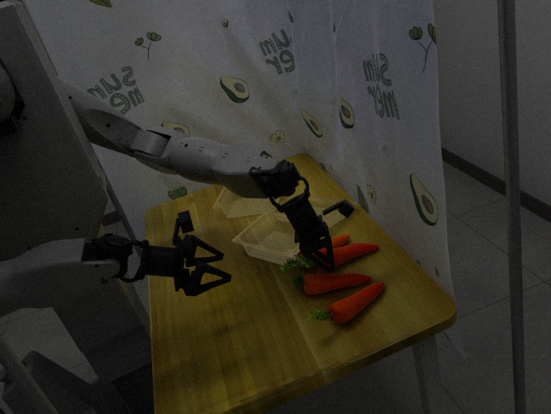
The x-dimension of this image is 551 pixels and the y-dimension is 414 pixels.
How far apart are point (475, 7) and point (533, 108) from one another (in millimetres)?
537

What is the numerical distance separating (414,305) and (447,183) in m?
1.95

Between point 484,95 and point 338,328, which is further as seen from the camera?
point 484,95

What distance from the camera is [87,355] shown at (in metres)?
1.20

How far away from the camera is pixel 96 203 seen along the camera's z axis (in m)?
1.06

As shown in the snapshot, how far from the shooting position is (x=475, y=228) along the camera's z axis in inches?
91.43

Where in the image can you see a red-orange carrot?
(323, 283)

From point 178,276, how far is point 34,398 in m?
0.32

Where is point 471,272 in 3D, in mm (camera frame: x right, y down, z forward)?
(834, 277, 2073)

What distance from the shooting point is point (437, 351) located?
0.99m

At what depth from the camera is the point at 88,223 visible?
1.07 meters

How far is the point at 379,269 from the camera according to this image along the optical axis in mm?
1078

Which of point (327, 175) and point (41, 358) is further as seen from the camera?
point (327, 175)

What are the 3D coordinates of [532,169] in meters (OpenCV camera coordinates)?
(1.170, -0.170, 2.221)

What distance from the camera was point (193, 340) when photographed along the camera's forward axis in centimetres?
103.7

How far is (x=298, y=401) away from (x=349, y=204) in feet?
3.33

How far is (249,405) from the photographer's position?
0.85 meters

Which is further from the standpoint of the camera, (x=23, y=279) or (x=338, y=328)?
(x=338, y=328)
